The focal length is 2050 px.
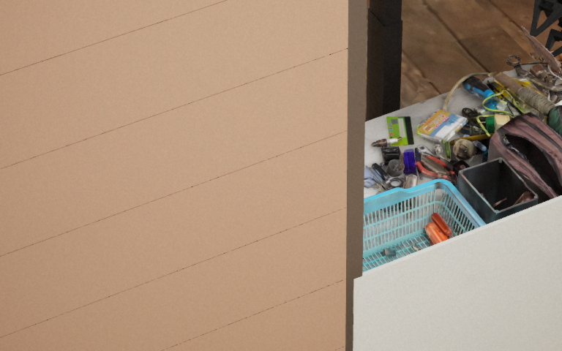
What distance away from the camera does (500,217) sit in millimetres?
3909

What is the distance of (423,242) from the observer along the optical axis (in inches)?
159.02

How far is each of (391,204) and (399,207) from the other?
0.135m

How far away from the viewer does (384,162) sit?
4212mm

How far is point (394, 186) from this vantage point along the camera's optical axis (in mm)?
4160

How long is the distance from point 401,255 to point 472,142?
0.357 metres

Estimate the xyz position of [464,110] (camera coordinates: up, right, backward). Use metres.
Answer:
(0.136, 0.386, -4.320)

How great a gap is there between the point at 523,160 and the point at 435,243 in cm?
23.7

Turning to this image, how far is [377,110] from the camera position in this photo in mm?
4706

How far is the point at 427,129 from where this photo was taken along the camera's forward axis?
14.009ft

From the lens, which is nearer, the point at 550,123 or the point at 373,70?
the point at 550,123

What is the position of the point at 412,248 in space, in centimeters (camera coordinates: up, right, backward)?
(-14.3, 25.8, -402.8)

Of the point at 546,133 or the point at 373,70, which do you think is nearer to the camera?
the point at 546,133

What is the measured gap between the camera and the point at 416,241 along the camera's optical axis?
4.041m

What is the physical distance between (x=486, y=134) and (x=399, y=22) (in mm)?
432

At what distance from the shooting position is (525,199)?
396.4cm

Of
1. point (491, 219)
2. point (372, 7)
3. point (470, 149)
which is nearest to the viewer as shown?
point (491, 219)
